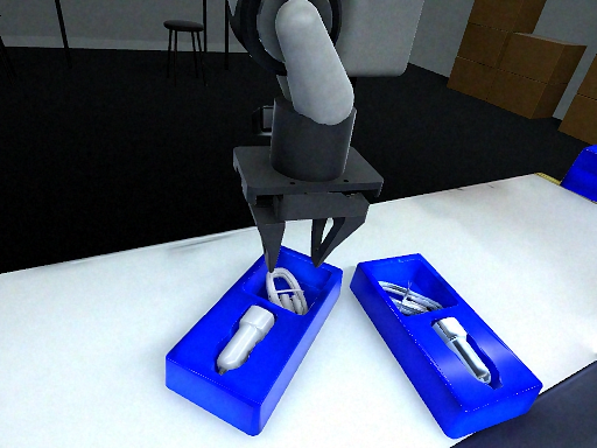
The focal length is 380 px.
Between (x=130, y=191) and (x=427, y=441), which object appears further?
(x=130, y=191)

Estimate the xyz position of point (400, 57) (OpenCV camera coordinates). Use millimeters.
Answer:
(205, -333, 771)

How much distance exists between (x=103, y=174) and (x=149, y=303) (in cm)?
182.4

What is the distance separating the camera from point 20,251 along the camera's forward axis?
4.620 ft

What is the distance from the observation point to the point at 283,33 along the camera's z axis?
0.196 metres

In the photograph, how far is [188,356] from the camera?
10.69 inches

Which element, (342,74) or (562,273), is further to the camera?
(562,273)

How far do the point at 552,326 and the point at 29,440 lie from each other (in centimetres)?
44.9

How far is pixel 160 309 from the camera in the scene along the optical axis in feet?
1.126

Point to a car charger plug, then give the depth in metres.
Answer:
(449, 331), 0.315 metres

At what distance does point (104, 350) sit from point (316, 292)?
0.190m

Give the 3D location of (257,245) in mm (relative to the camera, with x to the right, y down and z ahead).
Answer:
(-47, 24, 436)

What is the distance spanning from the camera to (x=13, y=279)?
352 mm

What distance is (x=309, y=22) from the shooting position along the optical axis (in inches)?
7.58

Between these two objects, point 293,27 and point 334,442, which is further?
point 334,442

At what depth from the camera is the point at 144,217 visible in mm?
1672

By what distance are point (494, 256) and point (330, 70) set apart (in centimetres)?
36.6

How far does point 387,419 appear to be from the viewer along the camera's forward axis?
0.284 metres

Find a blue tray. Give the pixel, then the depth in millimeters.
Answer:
(194, 369), 264 millimeters
